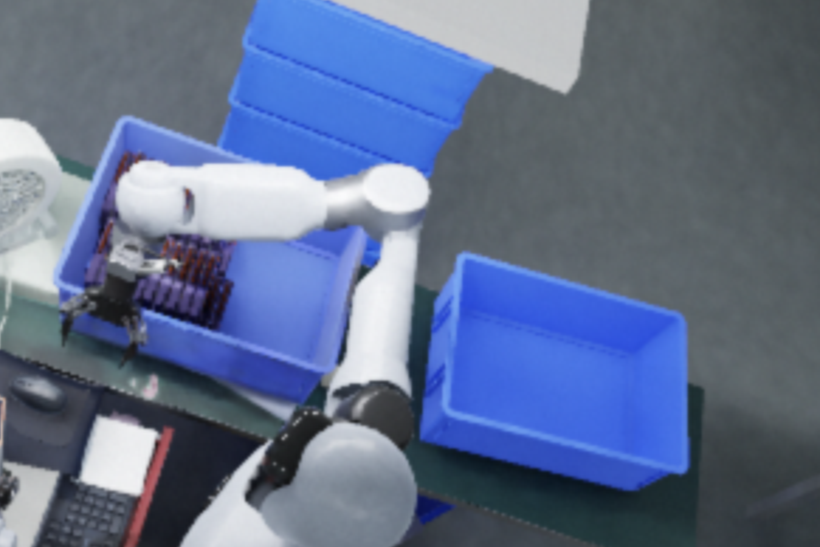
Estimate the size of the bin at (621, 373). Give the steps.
True size ≈ 50.9 cm
Edges: (431, 343), (687, 405)
Size in the image = √((687 − 431)² + (405 − 343)²) = 263 px
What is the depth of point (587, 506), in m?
1.901
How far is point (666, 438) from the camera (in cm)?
186.2
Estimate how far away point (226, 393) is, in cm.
178.2
